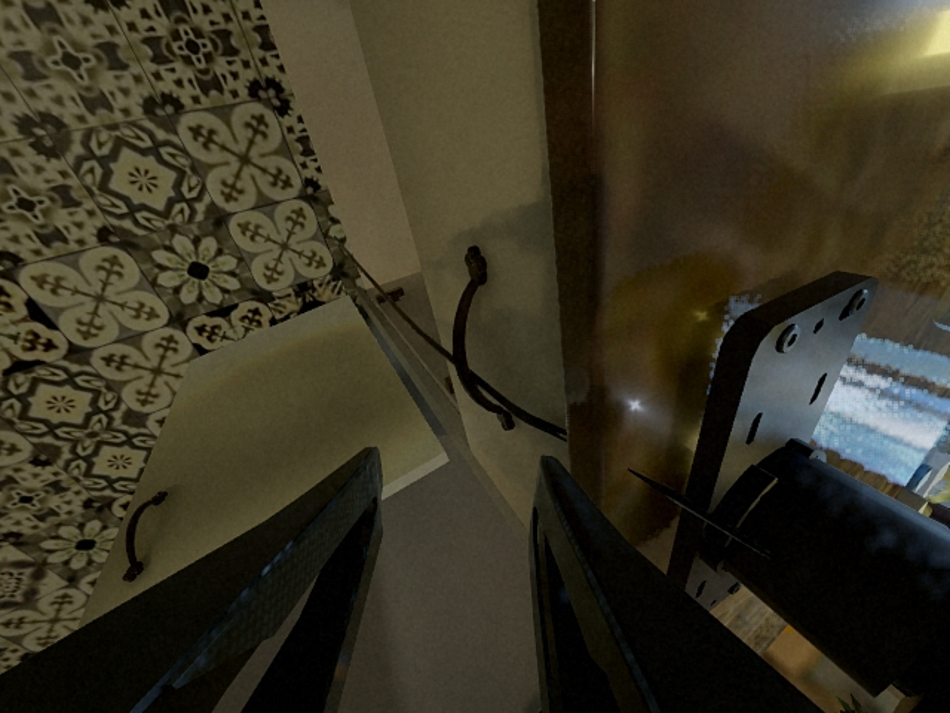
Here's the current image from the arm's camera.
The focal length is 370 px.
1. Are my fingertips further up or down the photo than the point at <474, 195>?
down
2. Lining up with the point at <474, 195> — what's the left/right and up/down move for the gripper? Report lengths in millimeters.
right: 0 / up: 56
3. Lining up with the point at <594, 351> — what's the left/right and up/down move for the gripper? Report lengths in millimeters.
right: 44 / up: 14
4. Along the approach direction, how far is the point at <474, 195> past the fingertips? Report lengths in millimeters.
125
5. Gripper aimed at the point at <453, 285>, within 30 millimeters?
yes
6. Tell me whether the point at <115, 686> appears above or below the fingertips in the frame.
below
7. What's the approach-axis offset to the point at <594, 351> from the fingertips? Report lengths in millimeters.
42
